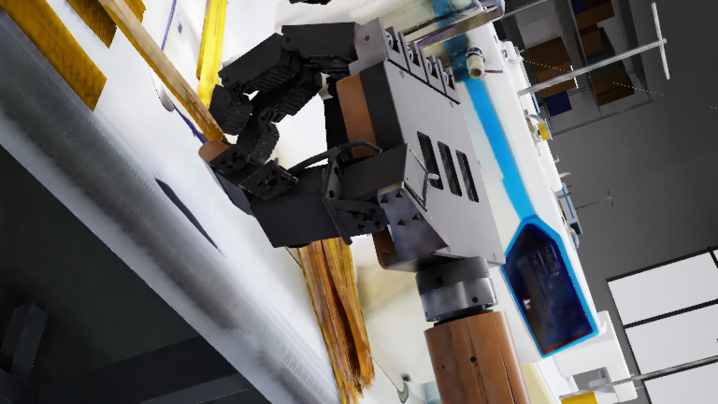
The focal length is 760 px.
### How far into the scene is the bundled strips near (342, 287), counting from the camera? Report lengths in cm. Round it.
77

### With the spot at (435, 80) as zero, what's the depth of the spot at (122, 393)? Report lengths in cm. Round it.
63

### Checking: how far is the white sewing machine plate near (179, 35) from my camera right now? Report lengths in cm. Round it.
63

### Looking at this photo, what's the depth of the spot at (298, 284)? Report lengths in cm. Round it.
70

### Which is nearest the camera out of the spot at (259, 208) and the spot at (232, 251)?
spot at (259, 208)

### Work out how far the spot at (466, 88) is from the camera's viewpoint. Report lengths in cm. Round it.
64

